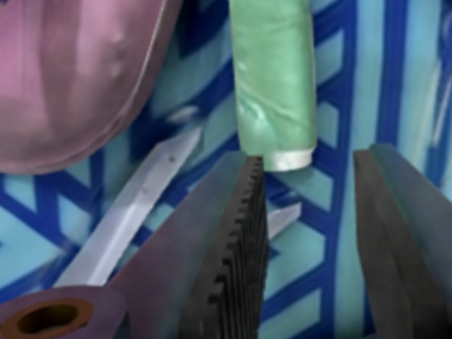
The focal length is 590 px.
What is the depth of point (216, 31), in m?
0.169
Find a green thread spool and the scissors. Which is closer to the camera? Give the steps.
Green thread spool: pixel (281, 48), depth ≈ 14.8 cm
Scissors: pixel (139, 187), depth ≈ 17.4 cm
Comparison: 14.8 < 17.4
Answer: green thread spool
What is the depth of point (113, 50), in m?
0.129
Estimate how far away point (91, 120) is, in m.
0.133
